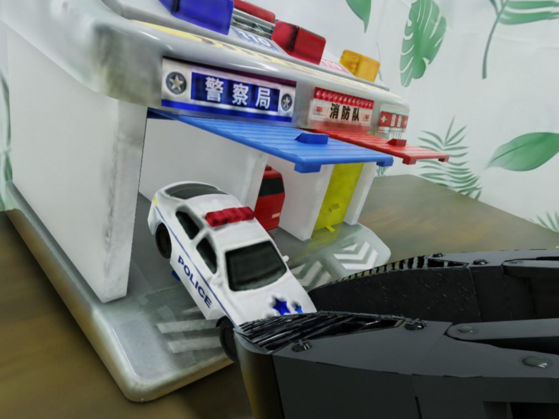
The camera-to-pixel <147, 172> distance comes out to 248 mm.
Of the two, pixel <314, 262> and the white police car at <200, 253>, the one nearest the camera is the white police car at <200, 253>.
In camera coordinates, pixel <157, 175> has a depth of 239 mm.
